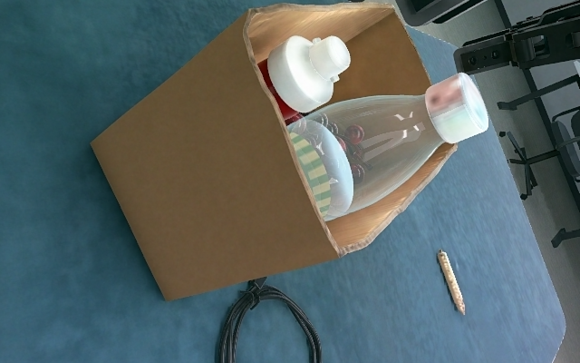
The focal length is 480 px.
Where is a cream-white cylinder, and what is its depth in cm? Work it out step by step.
Position in the image: (456, 299)
Opposite edges: (439, 249), (463, 314)
Size in pixels = √((463 − 439)² + (314 − 249)²) = 69 px
True size ≈ 9.6 cm
Depth = focal length × true size ÷ size in pixels = 480 × 9.6 ÷ 69 = 66.8 cm
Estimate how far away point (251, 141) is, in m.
0.244
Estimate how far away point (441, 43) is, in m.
1.068
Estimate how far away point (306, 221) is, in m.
0.237
